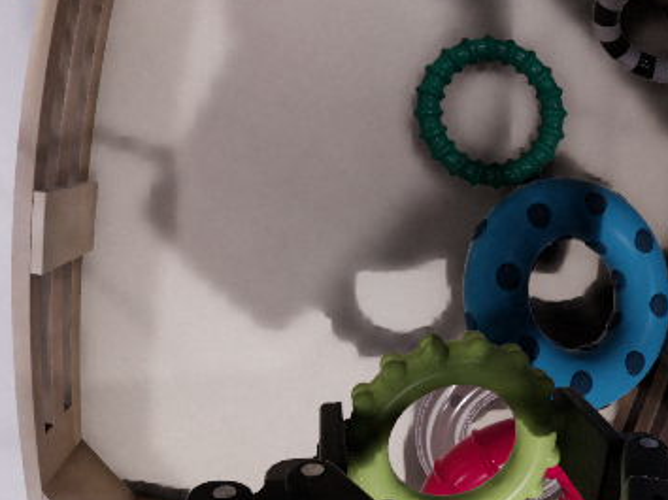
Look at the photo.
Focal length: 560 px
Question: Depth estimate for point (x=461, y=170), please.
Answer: Approximately 21.3 cm.

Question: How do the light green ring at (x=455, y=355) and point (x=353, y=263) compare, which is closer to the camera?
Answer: That would be the light green ring at (x=455, y=355).

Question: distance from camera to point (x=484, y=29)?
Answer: It's 21.3 cm away.

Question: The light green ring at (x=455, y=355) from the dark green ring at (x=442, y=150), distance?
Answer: Approximately 9.6 cm.

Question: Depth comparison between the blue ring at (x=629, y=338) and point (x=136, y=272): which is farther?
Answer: I'd go with point (x=136, y=272).

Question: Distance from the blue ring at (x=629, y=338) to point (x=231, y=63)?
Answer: My estimate is 19.1 cm.

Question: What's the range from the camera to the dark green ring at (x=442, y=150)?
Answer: It's 21.0 cm away.

